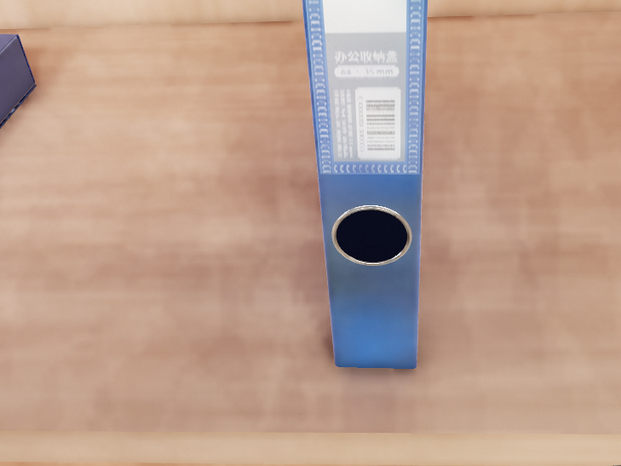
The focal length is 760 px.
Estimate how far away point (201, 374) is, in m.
0.337
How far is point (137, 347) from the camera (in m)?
0.350
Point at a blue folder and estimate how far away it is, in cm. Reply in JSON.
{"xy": [376, 200], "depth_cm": 26.7}
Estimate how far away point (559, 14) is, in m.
0.568
